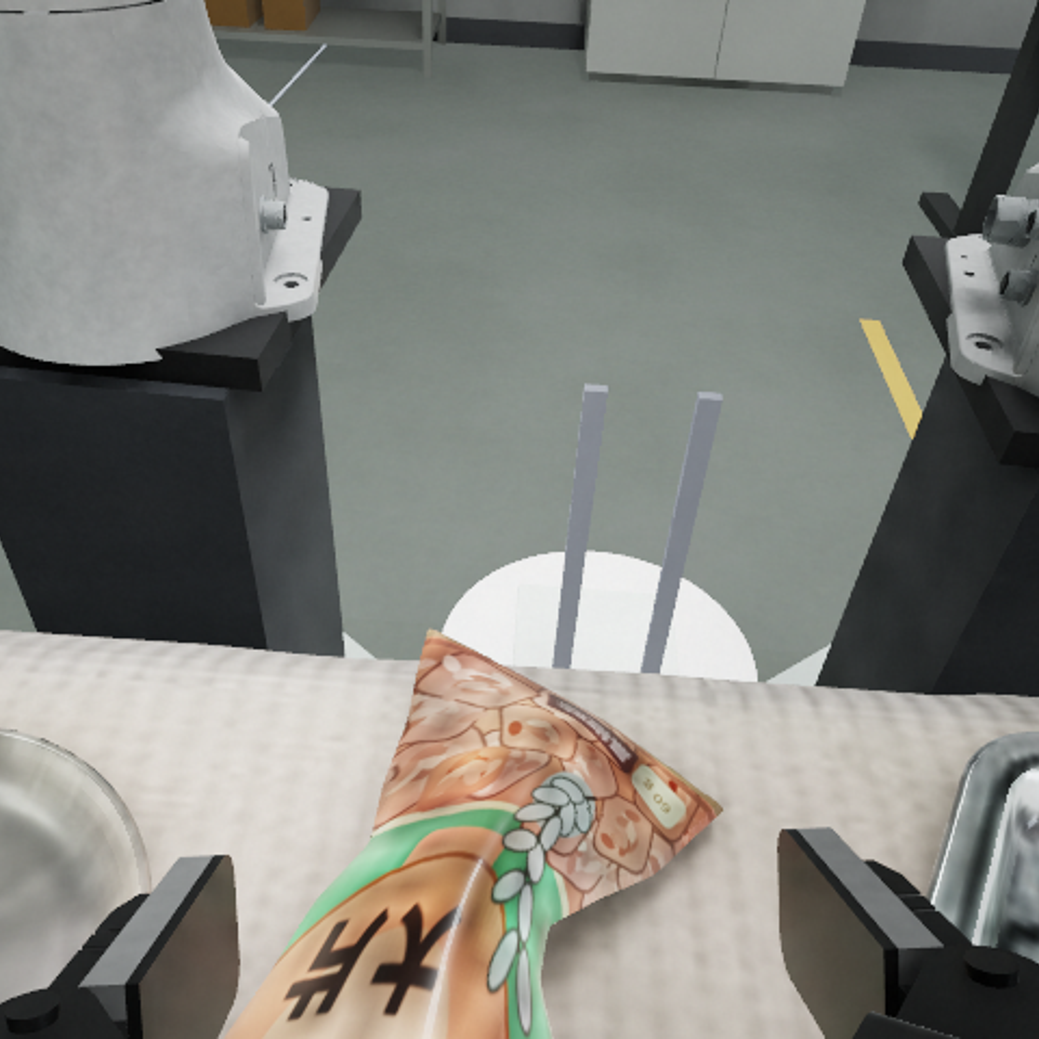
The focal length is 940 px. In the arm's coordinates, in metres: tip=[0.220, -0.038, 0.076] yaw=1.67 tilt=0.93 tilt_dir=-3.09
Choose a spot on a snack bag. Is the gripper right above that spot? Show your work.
Snack bag: pixel (553, 784)
Where the gripper would land: below the image
Gap right in the image ≈ 0.017 m
Gap up in the image ≈ 0.061 m
Image right, in the arm's axes = (cos(yaw), sin(yaw)) = (cos(1.67), sin(1.67)) = (-0.099, 0.995)
Image up, in the arm's axes = (-sin(yaw), cos(yaw)) = (-0.995, -0.099)
Move = gap right × image right + gap up × image up = 0.017 × (-0.099, 0.995) + 0.061 × (-0.995, -0.099) = (-0.062, 0.011) m
Target = tip + move = (0.220, -0.038) + (-0.062, 0.011) = (0.158, -0.027) m
Distance to move = √((-0.062)² + 0.011²) = 0.063 m
Lined up (within 0.02 m)? 0.063 ≥ 0.02, so no
